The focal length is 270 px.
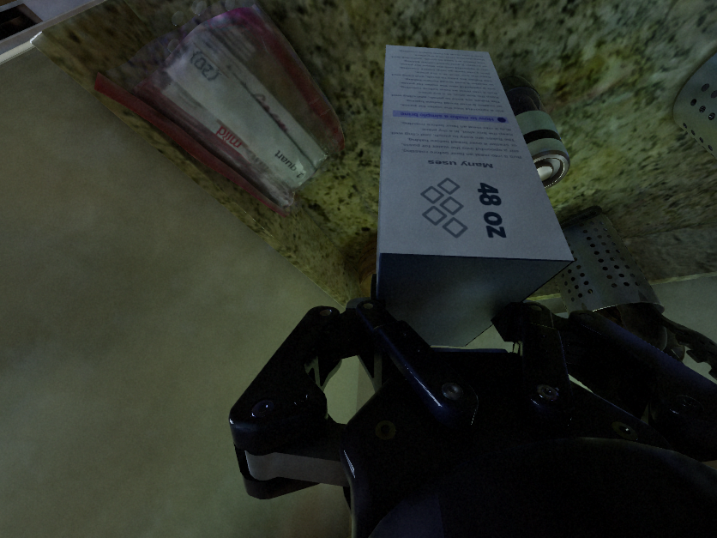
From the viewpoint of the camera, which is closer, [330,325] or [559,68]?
[330,325]

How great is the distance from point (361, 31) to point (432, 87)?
18.6 cm

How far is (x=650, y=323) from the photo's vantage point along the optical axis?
0.328m

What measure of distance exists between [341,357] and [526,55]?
35.8 centimetres

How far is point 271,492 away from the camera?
0.260 feet

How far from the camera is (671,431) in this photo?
0.216 feet

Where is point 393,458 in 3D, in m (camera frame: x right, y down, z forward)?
(0.009, 0.042, 0.063)

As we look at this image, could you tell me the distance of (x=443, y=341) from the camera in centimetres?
19.5

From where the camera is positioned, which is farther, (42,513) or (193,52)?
(193,52)

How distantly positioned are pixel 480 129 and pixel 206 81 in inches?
10.04

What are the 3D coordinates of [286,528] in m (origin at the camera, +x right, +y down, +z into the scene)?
(-0.084, 0.328, 0.381)

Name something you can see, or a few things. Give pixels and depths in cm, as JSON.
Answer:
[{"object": "clear plastic bag", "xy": [246, 75], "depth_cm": 25.8}]

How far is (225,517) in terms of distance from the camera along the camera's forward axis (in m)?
0.312

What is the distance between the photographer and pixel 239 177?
12.88 inches

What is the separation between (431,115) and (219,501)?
15.74 inches

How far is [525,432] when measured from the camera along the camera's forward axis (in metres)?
0.065

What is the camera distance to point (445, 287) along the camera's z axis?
0.115m

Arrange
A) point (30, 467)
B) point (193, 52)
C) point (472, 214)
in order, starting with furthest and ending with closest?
1. point (193, 52)
2. point (30, 467)
3. point (472, 214)
